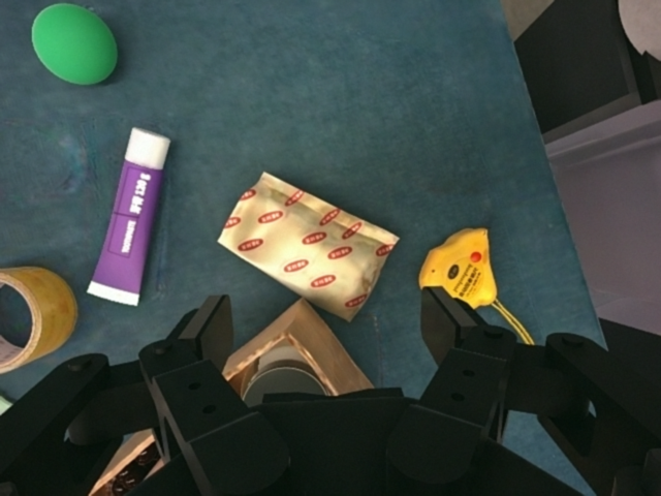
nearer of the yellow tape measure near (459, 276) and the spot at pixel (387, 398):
The spot at pixel (387, 398)
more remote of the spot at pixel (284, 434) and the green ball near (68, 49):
The green ball near (68, 49)
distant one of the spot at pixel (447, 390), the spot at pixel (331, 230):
The spot at pixel (331, 230)
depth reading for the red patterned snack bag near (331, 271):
0.362m
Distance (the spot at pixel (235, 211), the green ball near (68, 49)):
0.191m
